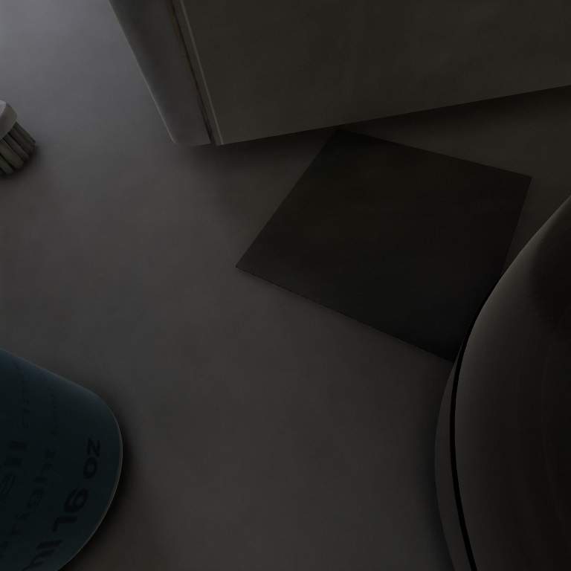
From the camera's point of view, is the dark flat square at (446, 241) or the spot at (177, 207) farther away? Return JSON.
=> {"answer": "spot at (177, 207)"}
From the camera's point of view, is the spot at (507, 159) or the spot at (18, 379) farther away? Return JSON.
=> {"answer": "spot at (507, 159)"}
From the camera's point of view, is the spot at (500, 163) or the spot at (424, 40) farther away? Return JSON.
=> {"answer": "spot at (500, 163)"}
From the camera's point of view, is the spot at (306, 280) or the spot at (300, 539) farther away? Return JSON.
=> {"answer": "spot at (306, 280)"}
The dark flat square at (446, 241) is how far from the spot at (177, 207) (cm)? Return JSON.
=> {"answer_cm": 13.7}
